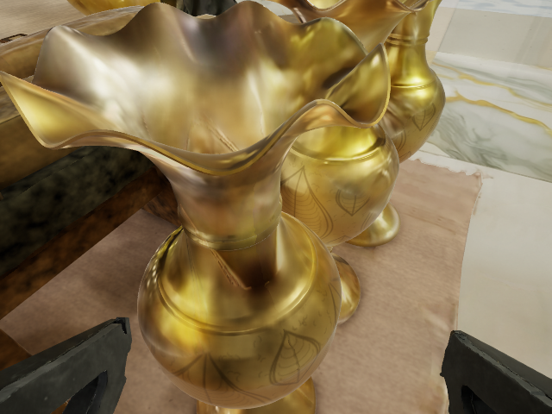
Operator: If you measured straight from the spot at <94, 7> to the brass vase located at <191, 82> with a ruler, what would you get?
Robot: approximately 49.6 inches
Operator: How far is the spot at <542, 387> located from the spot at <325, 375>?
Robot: approximately 12.5 inches
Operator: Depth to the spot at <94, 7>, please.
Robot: approximately 43.2 inches
